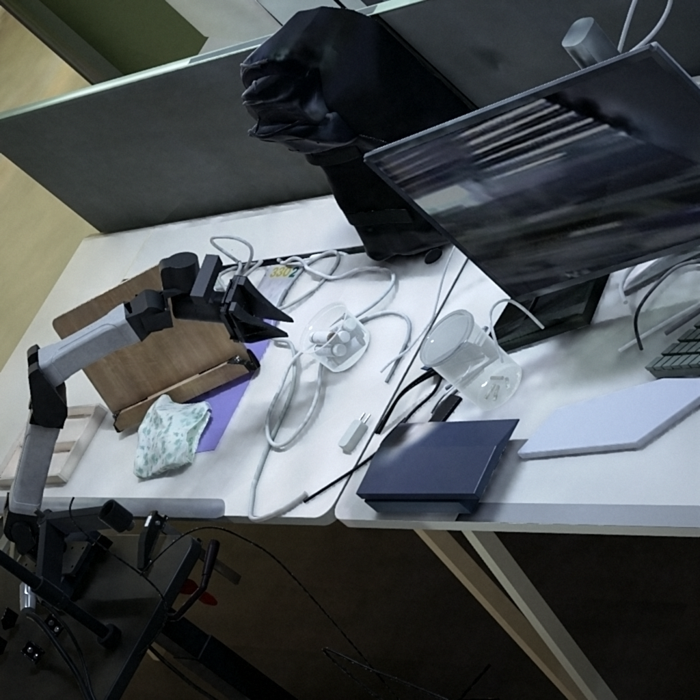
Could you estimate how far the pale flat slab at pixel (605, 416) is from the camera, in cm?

Roughly 339 cm

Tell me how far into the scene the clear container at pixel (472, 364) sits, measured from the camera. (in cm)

Roughly 358 cm

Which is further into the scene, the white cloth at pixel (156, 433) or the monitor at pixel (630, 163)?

The white cloth

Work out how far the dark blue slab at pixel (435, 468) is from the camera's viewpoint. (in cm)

Roughly 356 cm

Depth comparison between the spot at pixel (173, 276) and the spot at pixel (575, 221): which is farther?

The spot at pixel (173, 276)

